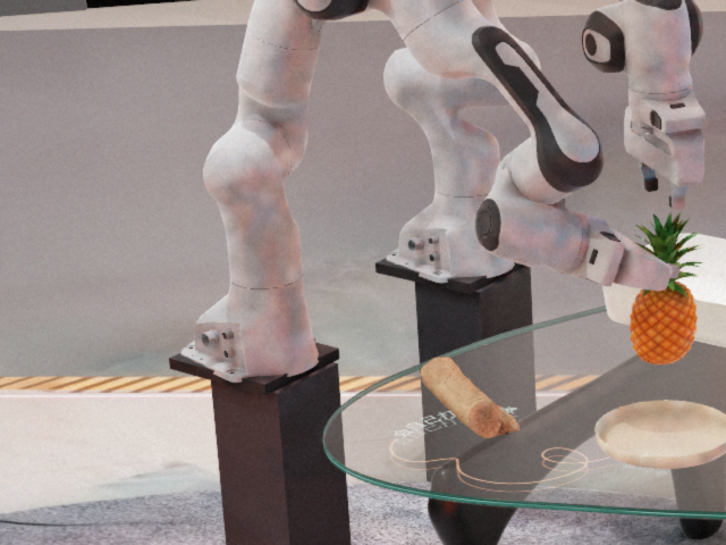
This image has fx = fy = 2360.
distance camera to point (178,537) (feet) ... 13.0
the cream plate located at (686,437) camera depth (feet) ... 10.8
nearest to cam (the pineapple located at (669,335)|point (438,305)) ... pineapple located at (669,335)
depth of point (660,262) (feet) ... 10.6
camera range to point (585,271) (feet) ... 10.7
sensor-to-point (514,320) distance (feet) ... 13.1
